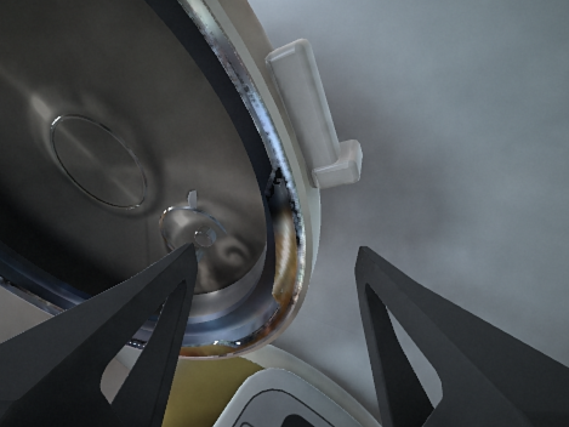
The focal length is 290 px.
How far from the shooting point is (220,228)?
162 millimetres

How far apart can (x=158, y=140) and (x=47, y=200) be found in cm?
11.6

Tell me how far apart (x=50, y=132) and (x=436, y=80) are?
19.3cm

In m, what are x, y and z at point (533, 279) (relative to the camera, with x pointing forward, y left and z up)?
(0.132, -0.112, -0.030)

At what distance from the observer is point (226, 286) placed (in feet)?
0.624

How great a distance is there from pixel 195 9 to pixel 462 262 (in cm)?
15.1

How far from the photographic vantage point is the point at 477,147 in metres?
0.120

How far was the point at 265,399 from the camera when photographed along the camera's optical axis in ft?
0.630

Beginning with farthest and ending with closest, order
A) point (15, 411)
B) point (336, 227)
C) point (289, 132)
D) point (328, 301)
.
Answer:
1. point (328, 301)
2. point (336, 227)
3. point (289, 132)
4. point (15, 411)

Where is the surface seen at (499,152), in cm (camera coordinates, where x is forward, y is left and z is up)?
(11.8, -8.6, 2.5)

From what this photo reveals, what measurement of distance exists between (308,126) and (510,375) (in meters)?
0.066

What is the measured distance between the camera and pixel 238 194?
142 mm

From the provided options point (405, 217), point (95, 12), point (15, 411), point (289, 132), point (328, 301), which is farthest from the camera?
point (328, 301)

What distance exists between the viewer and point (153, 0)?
0.077 metres

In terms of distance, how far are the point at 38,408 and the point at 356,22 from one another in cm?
15.1

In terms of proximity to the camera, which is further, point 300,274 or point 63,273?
point 63,273

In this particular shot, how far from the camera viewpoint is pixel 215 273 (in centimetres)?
18.7

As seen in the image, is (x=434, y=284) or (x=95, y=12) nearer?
(x=95, y=12)

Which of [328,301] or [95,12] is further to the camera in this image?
[328,301]

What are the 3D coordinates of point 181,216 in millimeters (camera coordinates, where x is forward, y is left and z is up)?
(168, 61, -2)

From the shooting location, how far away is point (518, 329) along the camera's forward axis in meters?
0.146

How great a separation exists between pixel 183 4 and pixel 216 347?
169 mm

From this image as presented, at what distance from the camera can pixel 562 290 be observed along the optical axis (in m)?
0.129
